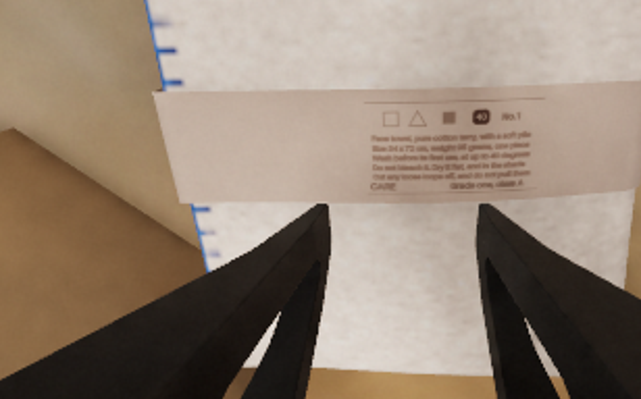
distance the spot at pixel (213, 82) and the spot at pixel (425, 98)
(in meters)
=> 0.070 m
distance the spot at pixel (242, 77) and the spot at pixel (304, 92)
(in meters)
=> 0.021 m
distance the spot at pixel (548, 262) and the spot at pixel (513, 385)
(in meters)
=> 0.033 m
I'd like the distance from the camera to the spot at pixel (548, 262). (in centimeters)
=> Close to 6.7 cm.
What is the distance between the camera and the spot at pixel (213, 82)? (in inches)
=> The depth is 5.7 in.
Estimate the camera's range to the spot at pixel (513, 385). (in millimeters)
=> 86 mm from the camera.
